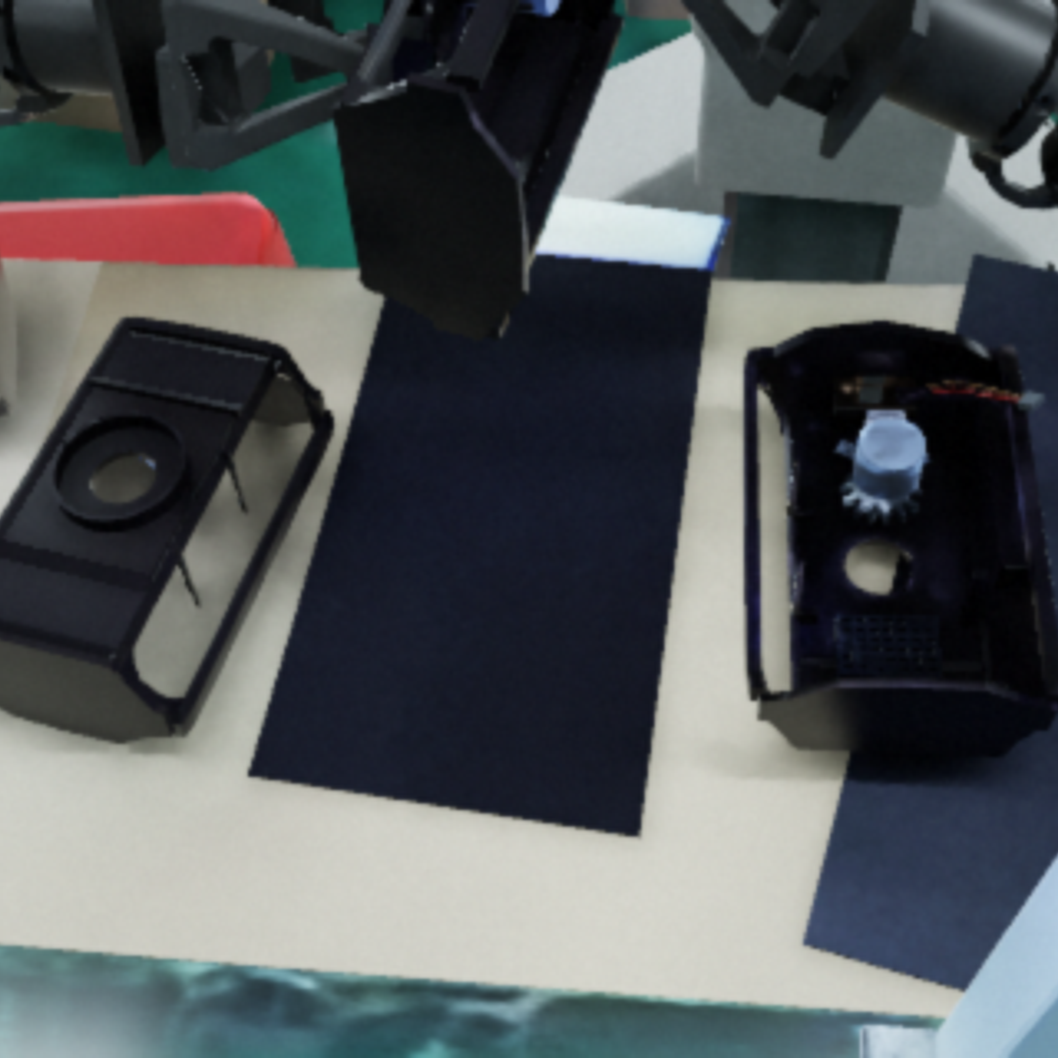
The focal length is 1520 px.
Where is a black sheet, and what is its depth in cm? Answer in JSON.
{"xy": [567, 447], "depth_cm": 73.4}
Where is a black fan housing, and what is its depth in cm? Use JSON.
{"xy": [431, 130], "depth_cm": 46.7}
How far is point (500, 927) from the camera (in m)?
0.603
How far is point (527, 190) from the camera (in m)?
0.585
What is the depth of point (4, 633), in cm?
62.1
